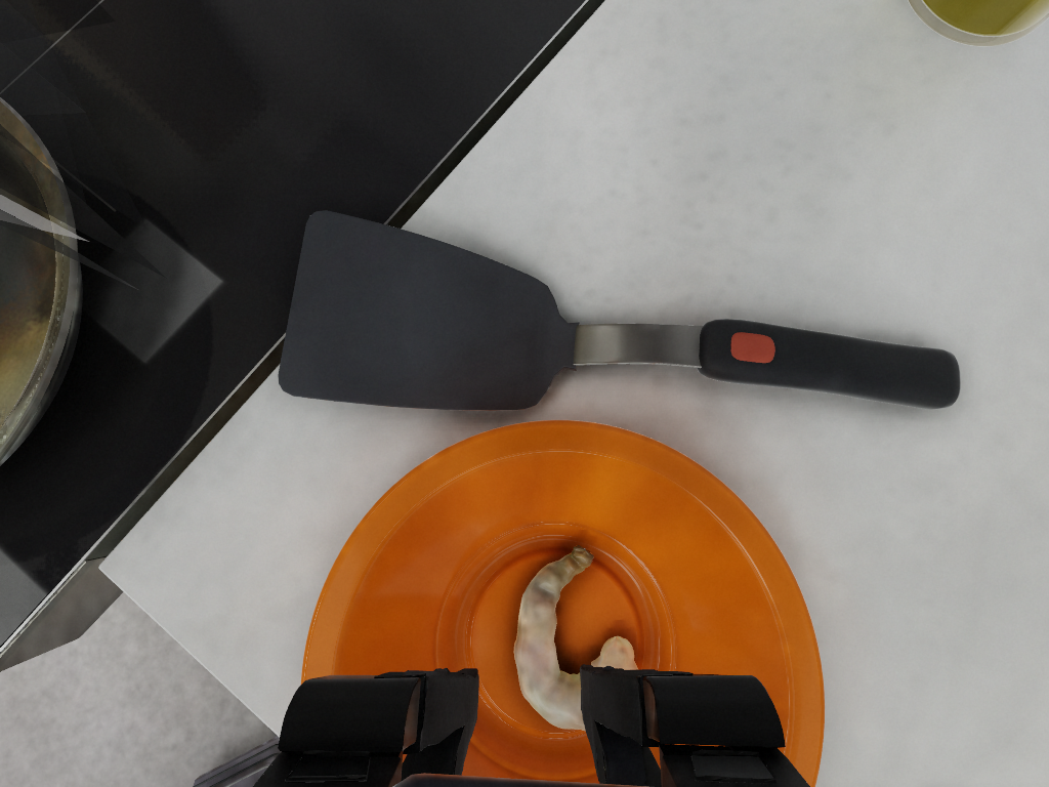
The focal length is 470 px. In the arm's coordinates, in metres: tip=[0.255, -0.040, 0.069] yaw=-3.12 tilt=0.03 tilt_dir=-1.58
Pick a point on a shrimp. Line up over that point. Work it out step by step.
Shrimp: pixel (559, 706)
Spot straight below the gripper: (528, 635)
Error right in the picture ≈ 0.012 m
Error up in the picture ≈ -0.023 m
Picture right, in the arm's axes = (cos(yaw), sin(yaw)) = (cos(-3.12), sin(-3.12)) = (-1.000, -0.022)
Picture up, in the arm's axes = (-sin(yaw), cos(yaw)) = (0.022, -1.000)
Move = error right * picture right + error up * picture up = 0.012 * (-1.000, -0.022) + (-0.023) * (0.022, -1.000) = (-0.013, 0.023) m
New position = tip + move = (0.255, -0.040) + (-0.013, 0.023) = (0.242, -0.017) m
Length of the move = sqrt((-0.013)^2 + 0.023^2) = 0.026 m
Lined up before the move (within 0.02 m)? 0.026 >= 0.02, so no
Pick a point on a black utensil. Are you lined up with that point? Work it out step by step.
Black utensil: pixel (347, 295)
Spot straight below the gripper: (528, 635)
Error right in the picture ≈ -0.072 m
Error up in the picture ≈ 0.131 m
Picture right, in the arm's axes = (cos(yaw), sin(yaw)) = (cos(-3.12), sin(-3.12)) = (-1.000, -0.022)
Picture up, in the arm's axes = (-sin(yaw), cos(yaw)) = (0.022, -1.000)
Move = error right * picture right + error up * picture up = -0.072 * (-1.000, -0.022) + 0.131 * (0.022, -1.000) = (0.075, -0.129) m
New position = tip + move = (0.255, -0.040) + (0.075, -0.129) = (0.330, -0.169) m
Length of the move = sqrt(0.075^2 + (-0.129)^2) = 0.149 m
Lined up (within 0.02 m)? 0.149 >= 0.02, so no
